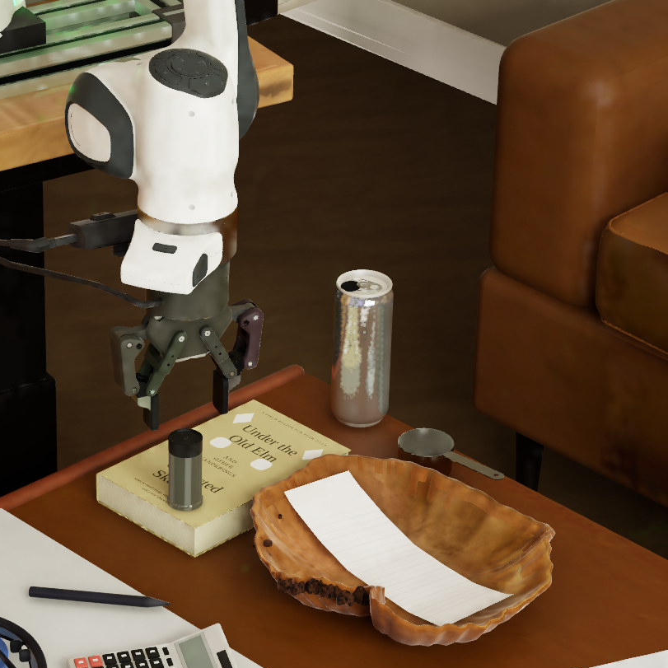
Planning a pinch grasp on the silver can: how wide is it? No need to be exact. Write numbers in words.
Answer: Six centimetres
Tell me the distance from the viewpoint to the white paper strip at 329,502. No need to be exact. Write numbers in words.
Answer: Two hundred ninety centimetres
Camera distance of the silver can? No need to be exact. Write numbers in words.
Answer: Three hundred five centimetres
